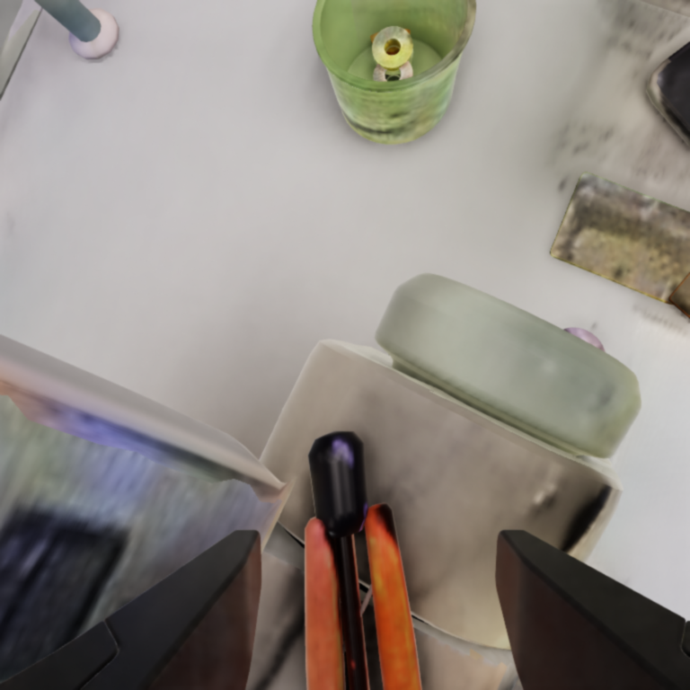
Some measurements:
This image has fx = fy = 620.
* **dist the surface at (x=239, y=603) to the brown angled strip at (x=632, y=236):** 31.6 centimeters
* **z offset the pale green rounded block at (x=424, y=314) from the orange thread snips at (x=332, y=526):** 3.3 centimeters
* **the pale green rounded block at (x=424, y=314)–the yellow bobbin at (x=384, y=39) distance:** 23.9 centimeters
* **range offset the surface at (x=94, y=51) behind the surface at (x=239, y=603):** 30.0 centimeters
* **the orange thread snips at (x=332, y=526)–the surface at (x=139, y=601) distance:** 6.2 centimeters
